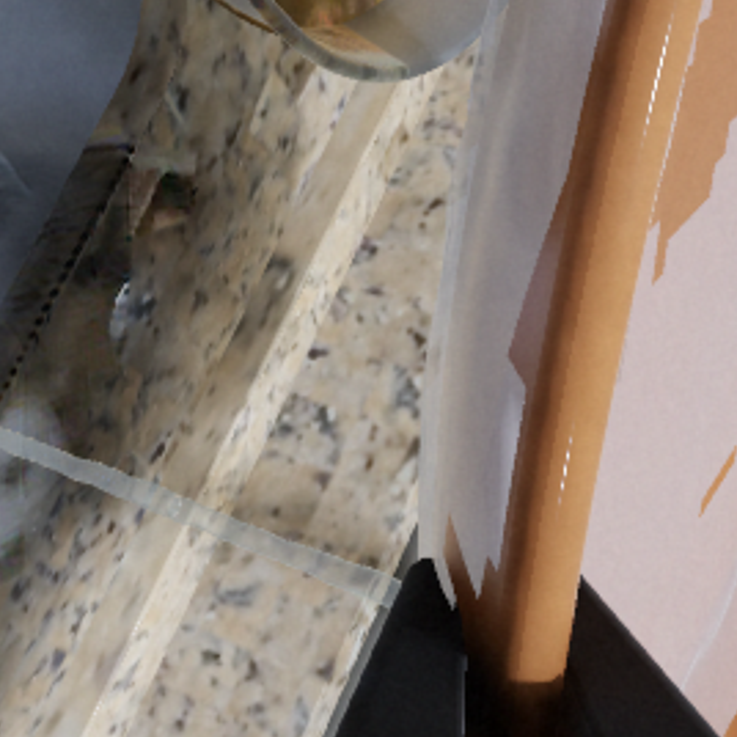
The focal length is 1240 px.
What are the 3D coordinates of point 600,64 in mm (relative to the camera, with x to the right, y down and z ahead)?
(12, -16, 66)

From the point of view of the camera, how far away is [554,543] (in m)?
0.07

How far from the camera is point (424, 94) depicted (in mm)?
622

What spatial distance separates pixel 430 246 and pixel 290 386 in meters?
0.09

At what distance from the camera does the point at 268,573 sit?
551 millimetres

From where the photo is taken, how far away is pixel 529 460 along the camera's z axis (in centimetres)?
7.1

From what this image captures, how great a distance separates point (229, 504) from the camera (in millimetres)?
566

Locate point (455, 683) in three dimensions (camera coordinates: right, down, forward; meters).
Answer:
(0.005, 0.019, 0.074)

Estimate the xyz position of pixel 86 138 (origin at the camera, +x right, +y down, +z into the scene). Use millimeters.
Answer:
(-112, -91, 505)

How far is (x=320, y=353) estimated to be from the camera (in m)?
0.59

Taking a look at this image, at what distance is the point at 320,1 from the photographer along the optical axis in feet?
1.49

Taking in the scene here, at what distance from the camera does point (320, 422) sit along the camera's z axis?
57.3 centimetres

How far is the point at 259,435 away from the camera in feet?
1.88
